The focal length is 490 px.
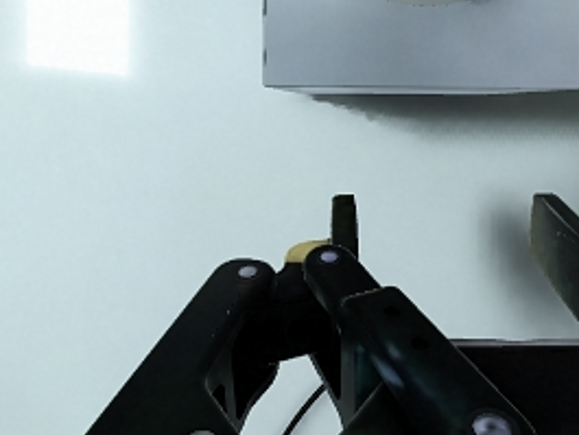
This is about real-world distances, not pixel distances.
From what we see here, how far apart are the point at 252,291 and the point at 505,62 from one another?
0.389ft

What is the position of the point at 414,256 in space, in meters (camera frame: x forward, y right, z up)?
(0.310, 0.080, -0.020)

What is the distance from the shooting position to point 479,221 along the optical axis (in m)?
0.300

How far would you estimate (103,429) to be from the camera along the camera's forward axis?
3.23 inches

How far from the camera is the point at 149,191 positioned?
31.8 centimetres

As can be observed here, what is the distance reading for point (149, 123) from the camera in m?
0.307

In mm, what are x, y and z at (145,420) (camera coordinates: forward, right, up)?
(83, -20, -28)

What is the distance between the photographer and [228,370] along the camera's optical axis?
102mm

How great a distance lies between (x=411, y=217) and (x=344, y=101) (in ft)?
0.272

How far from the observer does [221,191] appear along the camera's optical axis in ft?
1.027

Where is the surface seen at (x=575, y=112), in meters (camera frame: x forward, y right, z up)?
(0.276, 0.176, 0.065)

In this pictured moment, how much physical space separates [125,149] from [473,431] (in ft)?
0.926

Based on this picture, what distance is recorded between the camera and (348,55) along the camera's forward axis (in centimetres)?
16.4

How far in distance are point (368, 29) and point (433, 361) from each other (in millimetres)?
119

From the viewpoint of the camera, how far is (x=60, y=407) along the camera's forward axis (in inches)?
14.06

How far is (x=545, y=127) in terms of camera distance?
28.1 centimetres
